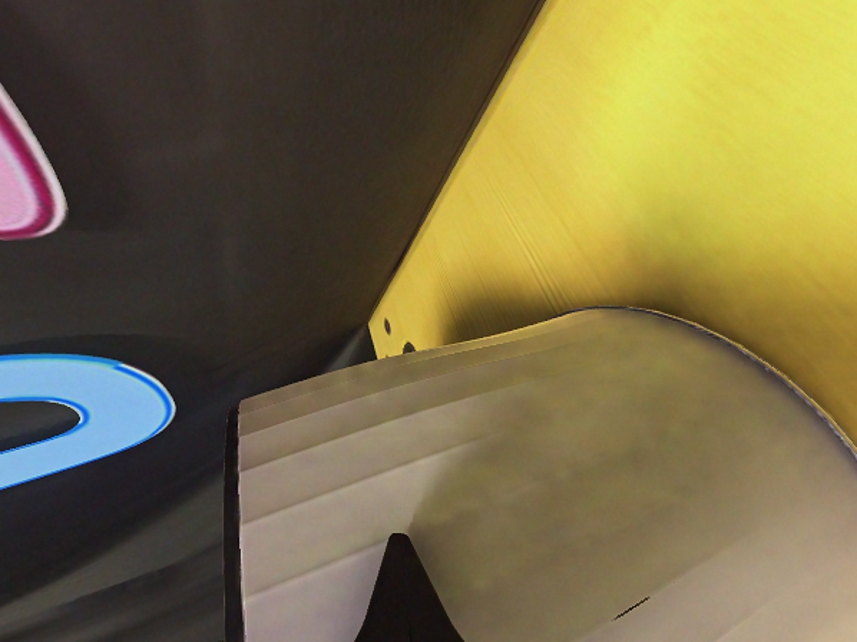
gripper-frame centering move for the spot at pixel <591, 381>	Right 0.091 meters, then up 0.021 meters.
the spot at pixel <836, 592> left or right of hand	Right.
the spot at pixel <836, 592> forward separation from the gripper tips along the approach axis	0.026 meters.
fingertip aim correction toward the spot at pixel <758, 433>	Right 0.156 meters, then up 0.004 meters.
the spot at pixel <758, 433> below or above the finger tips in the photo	Above.
